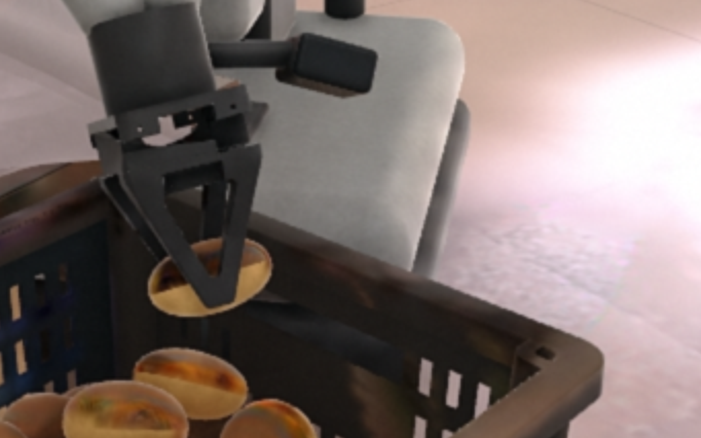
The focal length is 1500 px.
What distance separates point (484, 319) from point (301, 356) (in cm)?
13.6

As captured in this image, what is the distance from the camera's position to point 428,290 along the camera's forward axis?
79.2 centimetres

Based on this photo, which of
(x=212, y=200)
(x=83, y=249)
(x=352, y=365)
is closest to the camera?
(x=212, y=200)

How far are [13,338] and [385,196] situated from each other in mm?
329

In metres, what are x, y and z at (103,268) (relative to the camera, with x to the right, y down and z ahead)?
(-0.151, 0.030, 0.915)

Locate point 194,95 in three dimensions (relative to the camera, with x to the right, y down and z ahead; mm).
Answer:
(-75, -59, 718)

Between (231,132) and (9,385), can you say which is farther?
(9,385)

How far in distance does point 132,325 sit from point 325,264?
163mm

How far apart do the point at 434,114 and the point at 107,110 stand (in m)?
0.578

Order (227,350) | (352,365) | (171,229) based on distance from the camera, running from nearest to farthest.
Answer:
1. (171,229)
2. (352,365)
3. (227,350)

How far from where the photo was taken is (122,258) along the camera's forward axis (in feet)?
2.977

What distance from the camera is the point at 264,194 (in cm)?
109.2

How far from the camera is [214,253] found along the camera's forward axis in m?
0.730

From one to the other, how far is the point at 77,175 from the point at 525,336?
14.27 inches

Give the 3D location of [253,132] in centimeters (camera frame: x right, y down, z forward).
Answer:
(-7.6, -6.8, 117.9)

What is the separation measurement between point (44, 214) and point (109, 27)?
0.190 metres

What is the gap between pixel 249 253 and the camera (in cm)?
73.8

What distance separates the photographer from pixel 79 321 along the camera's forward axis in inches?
35.81

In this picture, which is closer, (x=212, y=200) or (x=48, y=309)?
(x=212, y=200)

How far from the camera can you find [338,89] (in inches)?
29.78

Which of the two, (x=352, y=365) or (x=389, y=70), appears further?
(x=389, y=70)

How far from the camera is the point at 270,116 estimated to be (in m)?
1.220

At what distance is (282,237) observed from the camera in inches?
33.26
